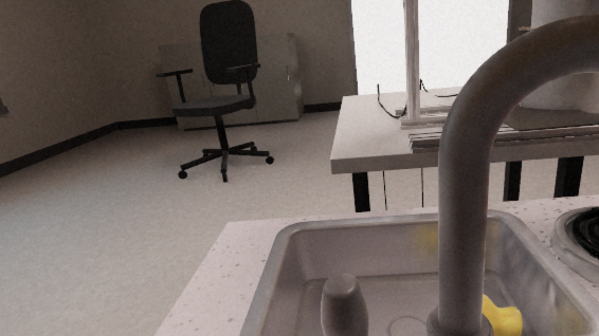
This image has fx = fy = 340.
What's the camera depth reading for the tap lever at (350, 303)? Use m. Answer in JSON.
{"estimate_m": 0.15}

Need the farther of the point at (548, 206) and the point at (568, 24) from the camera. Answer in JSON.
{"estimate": "point at (548, 206)"}

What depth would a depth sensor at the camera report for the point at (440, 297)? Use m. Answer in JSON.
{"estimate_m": 0.14}

